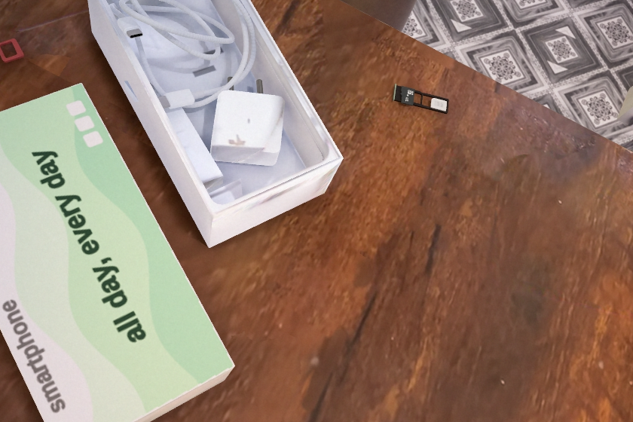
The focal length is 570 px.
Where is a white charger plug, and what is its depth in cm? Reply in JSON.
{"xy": [255, 123], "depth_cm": 36.7}
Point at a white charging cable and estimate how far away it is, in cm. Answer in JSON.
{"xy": [179, 98], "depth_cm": 36.1}
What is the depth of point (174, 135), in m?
0.335
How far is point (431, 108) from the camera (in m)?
0.439
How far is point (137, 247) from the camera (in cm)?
30.6
